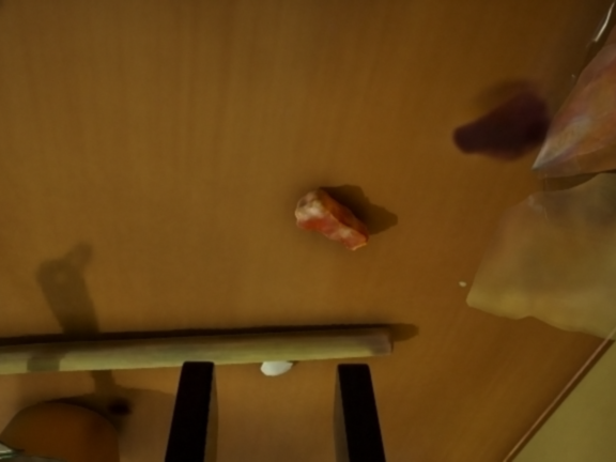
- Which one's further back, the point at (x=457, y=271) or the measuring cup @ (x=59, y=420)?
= measuring cup @ (x=59, y=420)
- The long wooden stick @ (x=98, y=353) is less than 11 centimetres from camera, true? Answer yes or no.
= no
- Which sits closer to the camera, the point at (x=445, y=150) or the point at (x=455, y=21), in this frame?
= point at (x=455, y=21)
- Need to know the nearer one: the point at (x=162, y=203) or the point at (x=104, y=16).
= point at (x=104, y=16)
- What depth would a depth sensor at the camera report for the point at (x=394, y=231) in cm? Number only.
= 21.0
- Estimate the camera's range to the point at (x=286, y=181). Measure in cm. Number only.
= 19.4
